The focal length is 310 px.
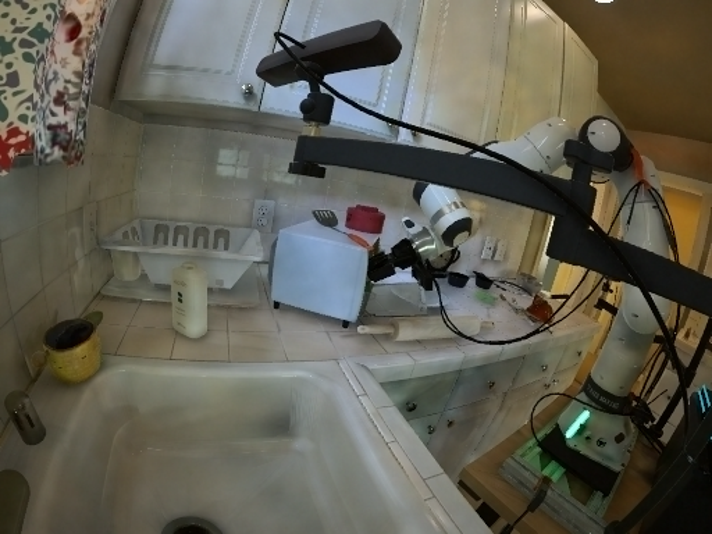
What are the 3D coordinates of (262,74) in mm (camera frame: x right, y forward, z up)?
(-104, 281, 212)

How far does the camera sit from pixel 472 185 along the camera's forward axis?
0.605ft

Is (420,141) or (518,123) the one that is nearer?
(420,141)

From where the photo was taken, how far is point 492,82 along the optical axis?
0.844 metres

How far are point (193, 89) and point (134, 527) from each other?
88.0 centimetres

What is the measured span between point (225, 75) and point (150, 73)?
190mm

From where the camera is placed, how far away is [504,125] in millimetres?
916

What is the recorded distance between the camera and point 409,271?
1347 millimetres

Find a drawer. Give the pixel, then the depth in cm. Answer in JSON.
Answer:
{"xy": [543, 365], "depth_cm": 96.0}

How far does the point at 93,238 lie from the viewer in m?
0.528

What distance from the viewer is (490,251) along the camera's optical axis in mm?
1501

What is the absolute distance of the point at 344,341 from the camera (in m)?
0.672

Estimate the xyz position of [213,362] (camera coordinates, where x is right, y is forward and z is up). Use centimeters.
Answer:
(-25.6, 49.1, -17.1)

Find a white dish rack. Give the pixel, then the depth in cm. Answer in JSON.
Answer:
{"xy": [123, 253], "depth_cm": 59.5}

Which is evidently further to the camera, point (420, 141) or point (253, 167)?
point (253, 167)

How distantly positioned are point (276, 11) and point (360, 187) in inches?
27.46

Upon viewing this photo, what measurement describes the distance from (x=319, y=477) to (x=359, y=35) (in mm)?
660

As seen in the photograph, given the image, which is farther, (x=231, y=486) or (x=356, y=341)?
(x=356, y=341)

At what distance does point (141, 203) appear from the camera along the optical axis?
842mm

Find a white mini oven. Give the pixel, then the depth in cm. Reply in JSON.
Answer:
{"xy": [302, 251], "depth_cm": 69.7}
